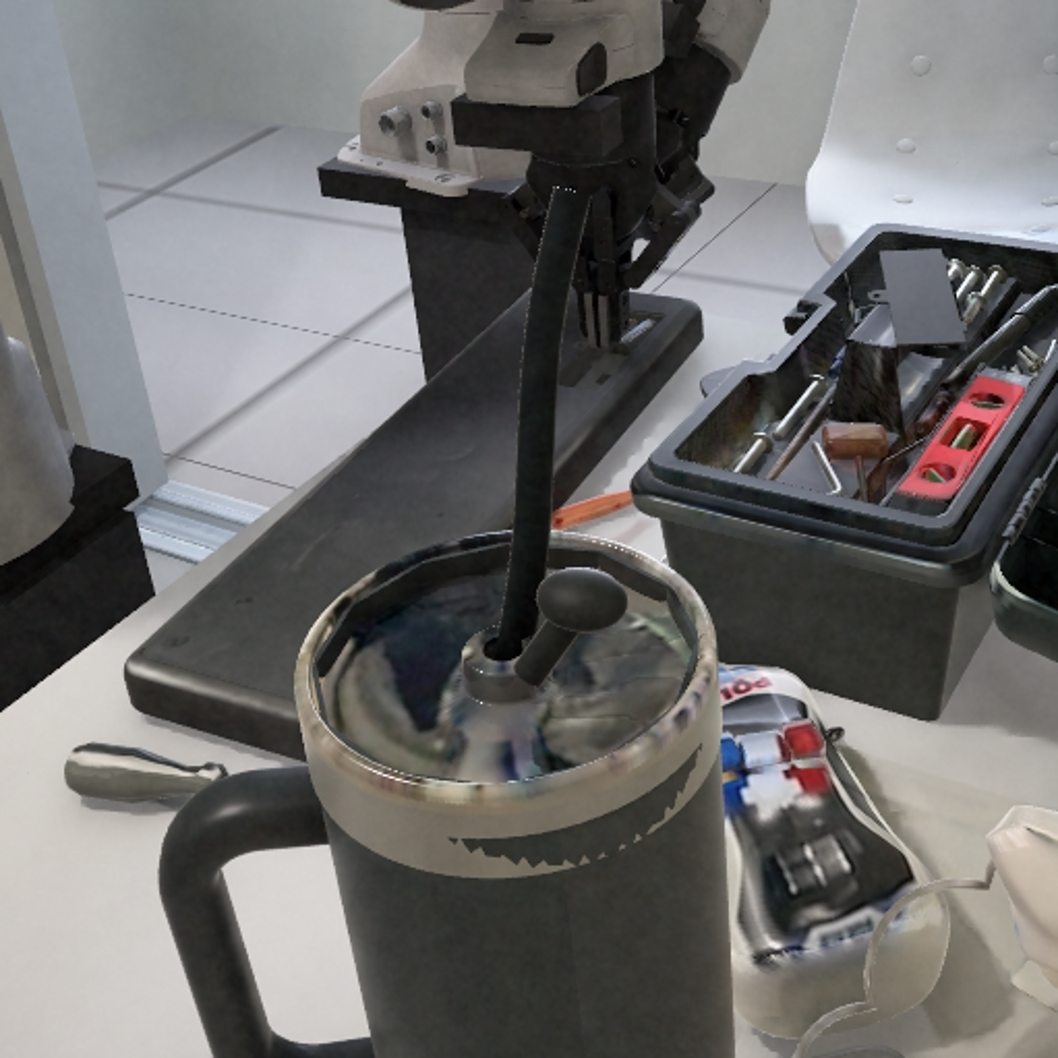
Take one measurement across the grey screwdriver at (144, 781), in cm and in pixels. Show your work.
Actual size ≈ 2.3 cm
Opposite edges: (142, 803), (149, 751)
Apparent size = √((149 − 142)² + (803 − 751)²) = 52 px
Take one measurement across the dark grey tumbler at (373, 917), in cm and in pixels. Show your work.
Actual size ≈ 13.8 cm
Opposite edges: (169, 928), (728, 900)
Apparent size = √((728 − 169)² + (928 − 900)²) = 560 px
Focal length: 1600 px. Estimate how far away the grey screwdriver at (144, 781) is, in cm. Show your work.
Depth = focal length × actual size ÷ apparent size = 1600 × 2.3 ÷ 52 = 70.8 cm
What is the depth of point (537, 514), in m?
0.375
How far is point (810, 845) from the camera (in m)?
0.587
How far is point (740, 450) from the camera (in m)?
0.787
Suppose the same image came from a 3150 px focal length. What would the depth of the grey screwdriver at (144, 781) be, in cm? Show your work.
Depth = focal length × actual size ÷ apparent size = 3150 × 2.3 ÷ 52 = 139.3 cm
